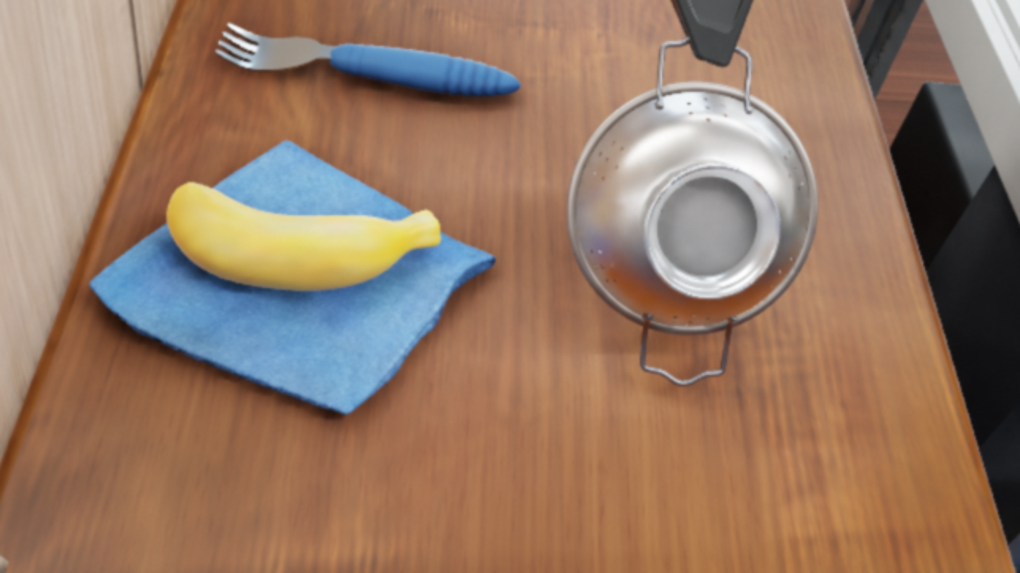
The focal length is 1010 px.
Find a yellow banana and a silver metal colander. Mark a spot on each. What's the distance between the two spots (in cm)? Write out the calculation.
Yellow banana: at (323, 260), depth ≈ 37.9 cm
Silver metal colander: at (708, 257), depth ≈ 36.5 cm
Gap in the image plane ≈ 14.3 cm
Depth gap = 37.9 − 36.5 = 1.4 cm
Distance = √(gap in the image plane² + depth gap²) = √(14.3² + 1.4²) = 14.4 cm
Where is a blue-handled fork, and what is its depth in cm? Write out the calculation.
Position in the image: (474, 78)
Opposite edges: (218, 44), (521, 87)
Size in pixels = √((521 − 218)² + (87 − 44)²) = 306 px
Actual size ≈ 14.4 cm
Distance from the camera = focal length × actual size ÷ size in pixels = 1010 × 14.4 ÷ 306 = 47.5 cm
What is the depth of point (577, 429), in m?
0.393
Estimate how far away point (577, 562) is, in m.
0.359
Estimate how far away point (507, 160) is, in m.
0.477
